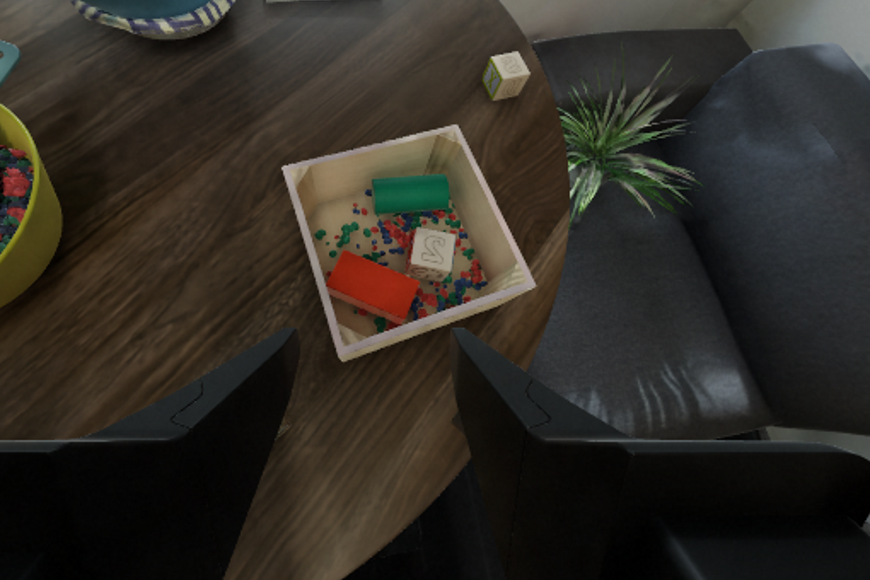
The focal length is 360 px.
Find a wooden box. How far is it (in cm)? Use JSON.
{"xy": [338, 173], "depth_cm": 27.1}
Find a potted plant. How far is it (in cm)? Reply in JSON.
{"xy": [592, 166], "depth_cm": 94.7}
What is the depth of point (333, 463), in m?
0.245
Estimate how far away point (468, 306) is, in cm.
22.7
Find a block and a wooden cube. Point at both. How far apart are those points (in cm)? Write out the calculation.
Block: at (440, 249), depth ≈ 26.6 cm
Wooden cube: at (512, 69), depth ≈ 34.1 cm
Gap across the image ≈ 18.5 cm
Depth gap = 34.1 - 26.6 = 7.5 cm
Distance = √(gap across the image² + depth gap²) = √(18.5² + 7.5²) = 20.0 cm
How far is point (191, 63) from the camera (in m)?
0.346
